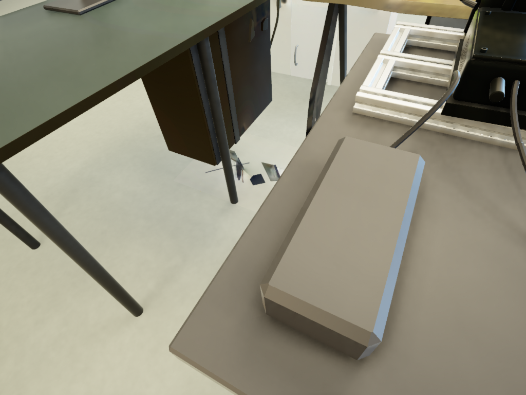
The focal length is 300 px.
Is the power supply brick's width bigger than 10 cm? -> No
